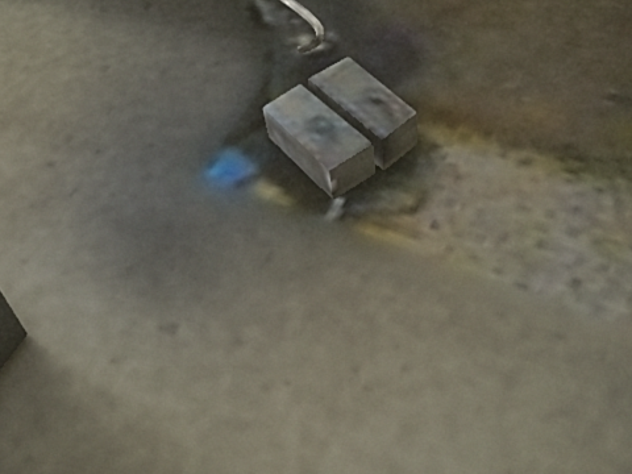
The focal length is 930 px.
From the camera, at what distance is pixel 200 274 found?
23.24 inches

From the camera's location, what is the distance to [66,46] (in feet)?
2.403

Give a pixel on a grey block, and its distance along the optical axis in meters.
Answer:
(315, 137), 0.610 meters

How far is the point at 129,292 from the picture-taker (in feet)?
1.923

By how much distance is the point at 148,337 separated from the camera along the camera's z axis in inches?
22.27

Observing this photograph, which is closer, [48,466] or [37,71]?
[48,466]

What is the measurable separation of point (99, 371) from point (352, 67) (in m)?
0.268

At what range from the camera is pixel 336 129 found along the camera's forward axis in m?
0.612

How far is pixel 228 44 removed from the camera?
2.353 ft

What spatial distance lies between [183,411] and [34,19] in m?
0.392

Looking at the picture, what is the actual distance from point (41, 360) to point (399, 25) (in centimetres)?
36.3

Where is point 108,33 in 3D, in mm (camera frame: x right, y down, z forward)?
(-168, -165, 738)

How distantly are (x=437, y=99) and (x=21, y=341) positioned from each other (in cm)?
32.7

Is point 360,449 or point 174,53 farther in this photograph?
point 174,53

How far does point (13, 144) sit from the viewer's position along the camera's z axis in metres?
0.673

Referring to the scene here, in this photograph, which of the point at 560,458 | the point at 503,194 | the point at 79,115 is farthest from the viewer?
the point at 79,115

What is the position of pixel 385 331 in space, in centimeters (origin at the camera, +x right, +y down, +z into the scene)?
(4.0, 5.5, 55.6)

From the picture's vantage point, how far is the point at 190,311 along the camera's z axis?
1.885 ft
